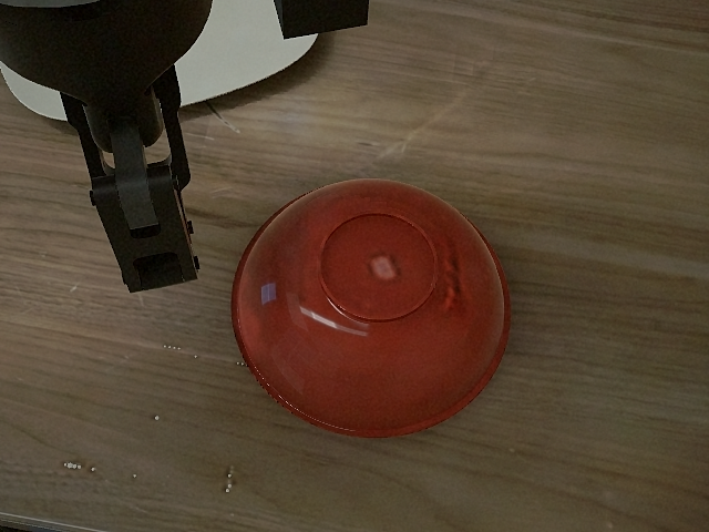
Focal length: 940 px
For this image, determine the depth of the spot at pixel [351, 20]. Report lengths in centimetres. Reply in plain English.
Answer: 27.1 cm from the camera.
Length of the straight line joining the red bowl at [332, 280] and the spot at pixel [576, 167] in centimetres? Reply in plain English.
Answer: Somewhere around 19.8 cm.
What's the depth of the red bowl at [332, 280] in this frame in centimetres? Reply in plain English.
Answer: 51.1 cm.
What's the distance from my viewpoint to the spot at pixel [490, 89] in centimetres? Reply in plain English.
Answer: Close to 63.4 cm.
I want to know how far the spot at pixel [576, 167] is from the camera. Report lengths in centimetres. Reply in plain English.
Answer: Depth: 61.0 cm.
